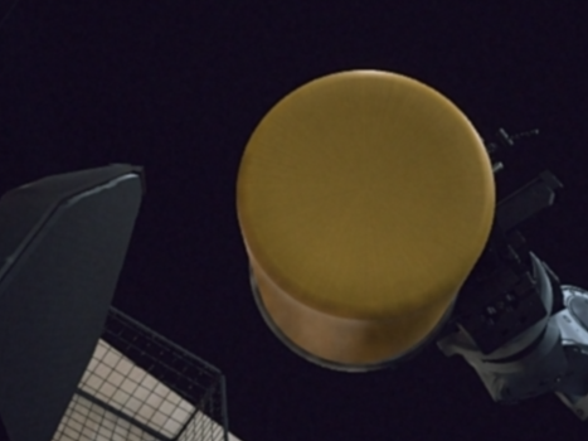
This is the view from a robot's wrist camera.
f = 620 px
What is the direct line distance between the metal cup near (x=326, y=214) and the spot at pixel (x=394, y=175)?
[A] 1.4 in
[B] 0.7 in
B
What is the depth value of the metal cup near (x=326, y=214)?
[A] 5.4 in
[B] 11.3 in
A
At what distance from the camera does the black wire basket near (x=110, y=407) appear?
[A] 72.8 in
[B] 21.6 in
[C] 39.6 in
B
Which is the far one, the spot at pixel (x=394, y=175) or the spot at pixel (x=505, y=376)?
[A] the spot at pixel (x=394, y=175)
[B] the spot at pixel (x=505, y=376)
B
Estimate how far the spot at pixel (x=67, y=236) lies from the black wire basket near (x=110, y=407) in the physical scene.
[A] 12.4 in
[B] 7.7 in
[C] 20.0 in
C
